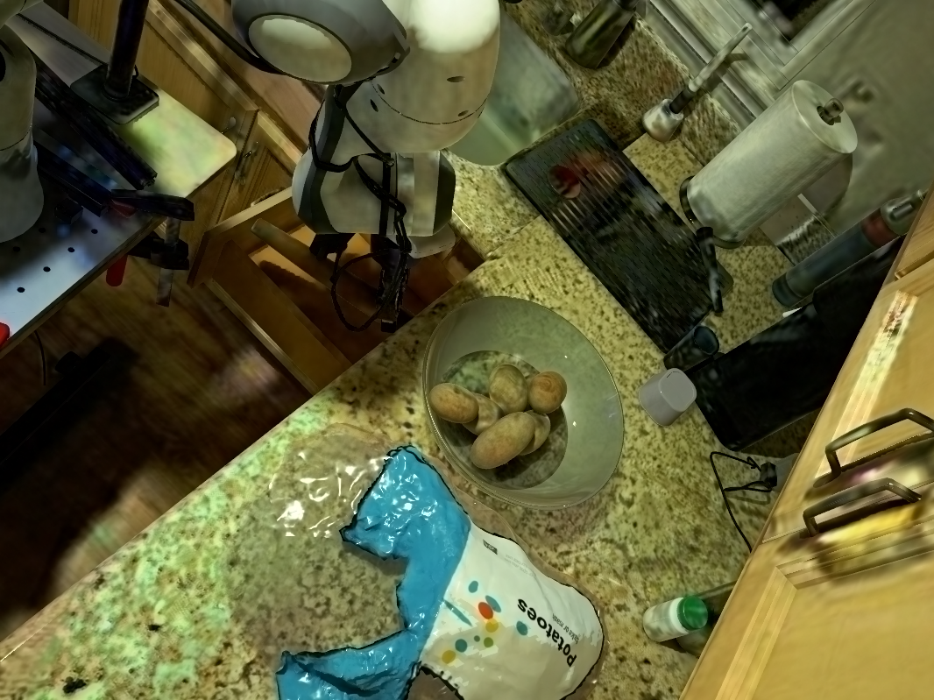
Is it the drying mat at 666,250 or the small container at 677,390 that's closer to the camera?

small container

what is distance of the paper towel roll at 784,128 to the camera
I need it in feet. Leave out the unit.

4

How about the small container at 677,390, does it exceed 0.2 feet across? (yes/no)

yes

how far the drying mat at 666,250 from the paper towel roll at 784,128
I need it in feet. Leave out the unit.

1

